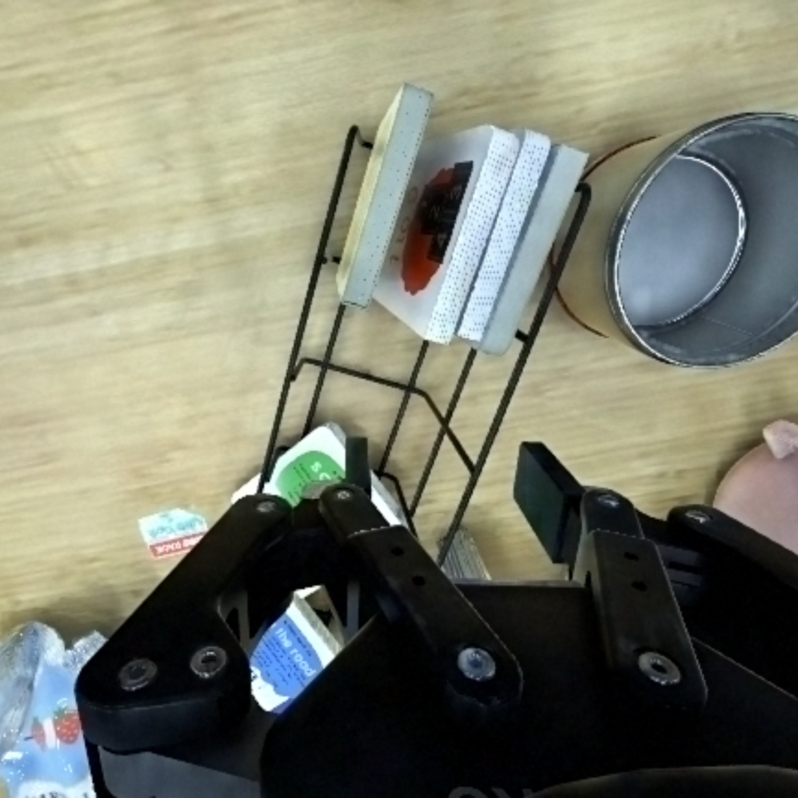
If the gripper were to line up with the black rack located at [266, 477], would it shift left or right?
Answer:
left
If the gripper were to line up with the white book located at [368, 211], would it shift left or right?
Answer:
left
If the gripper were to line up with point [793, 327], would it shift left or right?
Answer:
right
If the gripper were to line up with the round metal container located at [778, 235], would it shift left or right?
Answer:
right
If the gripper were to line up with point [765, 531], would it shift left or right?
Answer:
right
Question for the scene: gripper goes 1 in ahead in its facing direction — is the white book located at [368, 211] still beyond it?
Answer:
yep
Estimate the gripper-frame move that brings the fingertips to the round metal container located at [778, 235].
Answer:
right 7.7 in, up 2.9 in, forward 4.8 in
